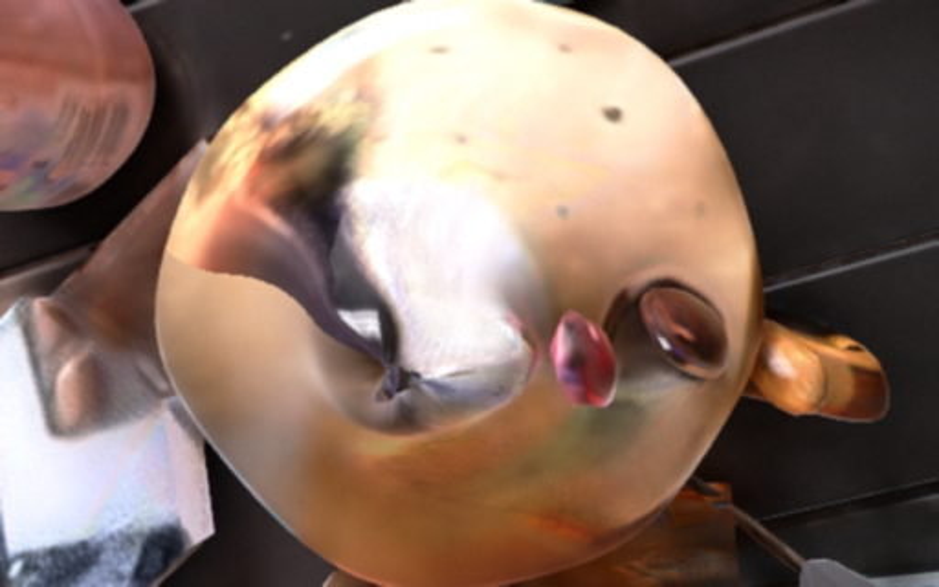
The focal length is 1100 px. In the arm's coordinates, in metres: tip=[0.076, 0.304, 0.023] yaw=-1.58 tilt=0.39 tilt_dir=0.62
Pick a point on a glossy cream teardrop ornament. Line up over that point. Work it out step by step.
Glossy cream teardrop ornament: at (477, 243)
Going straight down, the gripper lands at: (533, 451)
Gap right in the picture ≈ -0.003 m
Gap up in the picture ≈ 0.037 m
Picture right, in the arm's axes = (cos(yaw), sin(yaw)) = (cos(-1.58), sin(-1.58)) = (-0.009, -1.000)
Picture up, in the arm's axes = (-sin(yaw), cos(yaw)) = (1.000, -0.009)
Move = gap right · picture right + gap up · picture up = -0.003 · (-0.009, -1.000) + 0.037 · (1.000, -0.009) = (0.037, 0.003) m
Goal = tip + move = (0.076, 0.304) + (0.037, 0.003) = (0.113, 0.307) m
Distance to move = √(0.037² + 0.003²) = 0.037 m
Lined up already (within 0.02 m)? 0.037 ≥ 0.02, so no
